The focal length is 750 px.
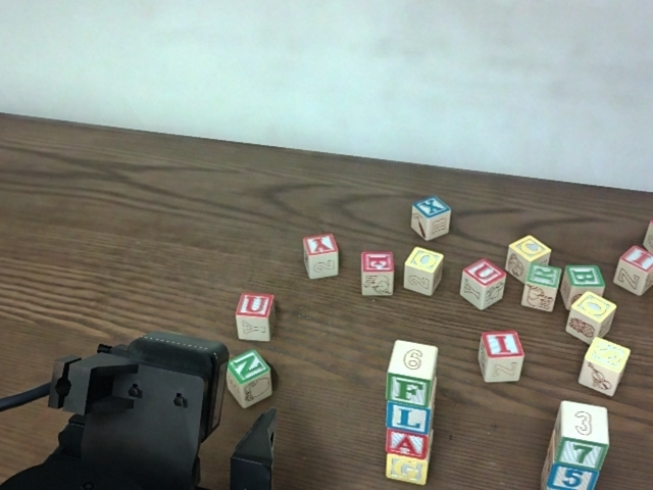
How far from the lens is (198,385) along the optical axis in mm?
318

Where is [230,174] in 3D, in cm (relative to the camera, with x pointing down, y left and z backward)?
(-8.5, 11.5, -89.8)

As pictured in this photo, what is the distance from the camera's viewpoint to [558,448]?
49.7 cm

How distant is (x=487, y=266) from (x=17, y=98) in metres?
0.671

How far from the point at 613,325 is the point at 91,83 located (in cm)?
68.3

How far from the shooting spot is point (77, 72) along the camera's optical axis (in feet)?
3.121

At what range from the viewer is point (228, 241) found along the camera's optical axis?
31.41 inches

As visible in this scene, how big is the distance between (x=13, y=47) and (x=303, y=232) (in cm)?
46.4

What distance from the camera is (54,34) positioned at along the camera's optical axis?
92.4cm

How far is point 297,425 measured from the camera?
0.611m

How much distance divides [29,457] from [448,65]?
0.566 m

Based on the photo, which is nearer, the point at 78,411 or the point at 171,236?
the point at 78,411

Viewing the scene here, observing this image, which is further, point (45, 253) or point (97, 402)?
point (45, 253)

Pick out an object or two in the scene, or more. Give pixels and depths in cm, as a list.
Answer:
- letter block [375,274]: 71.0 cm

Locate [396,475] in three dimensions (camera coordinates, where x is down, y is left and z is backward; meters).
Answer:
(0.174, -0.053, -0.567)

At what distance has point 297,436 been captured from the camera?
0.602m

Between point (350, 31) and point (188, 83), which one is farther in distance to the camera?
point (188, 83)

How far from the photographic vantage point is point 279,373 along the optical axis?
654 millimetres
